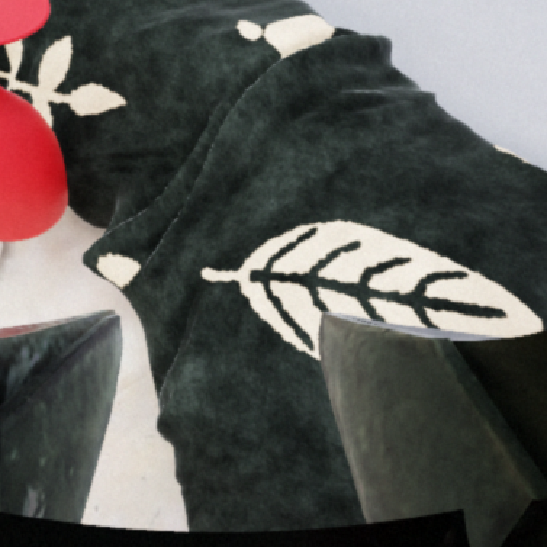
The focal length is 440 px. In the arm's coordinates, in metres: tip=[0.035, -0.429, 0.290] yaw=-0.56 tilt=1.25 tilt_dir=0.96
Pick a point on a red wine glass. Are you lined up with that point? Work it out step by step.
Red wine glass: at (15, 163)
Where the gripper would land, going straight down: (162, 461)
Offset right in the picture ≈ -0.116 m
Offset up in the picture ≈ 0.145 m
Picture right, in the arm's axes = (cos(yaw), sin(yaw)) = (cos(-0.56), sin(-0.56)) = (0.847, -0.531)
Picture up, in the arm's axes = (-sin(yaw), cos(yaw)) = (0.531, 0.847)
Move = offset right × picture right + offset up × picture up = -0.116 × (0.847, -0.531) + 0.145 × (0.531, 0.847) = (-0.021, 0.184) m
New position = tip + move = (0.035, -0.429) + (-0.021, 0.184) = (0.014, -0.245) m
Distance to move = √((-0.021)² + 0.184²) = 0.185 m
Lined up (within 0.02 m)? 0.185 ≥ 0.02, so no
